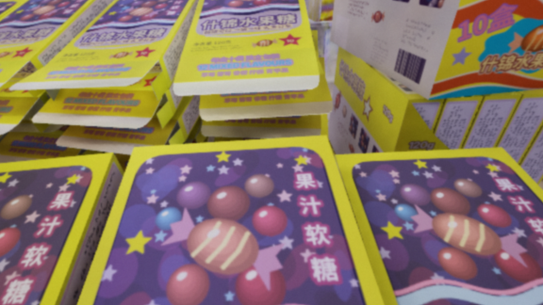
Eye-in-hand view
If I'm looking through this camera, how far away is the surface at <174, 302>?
It's 0.088 m away.
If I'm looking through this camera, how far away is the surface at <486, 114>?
It's 0.252 m away.
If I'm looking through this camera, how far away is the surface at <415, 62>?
It's 0.245 m away.
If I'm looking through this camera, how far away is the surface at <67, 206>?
It's 0.110 m away.
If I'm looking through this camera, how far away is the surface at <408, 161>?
It's 0.179 m away.
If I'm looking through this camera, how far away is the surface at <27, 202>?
It's 0.111 m away.
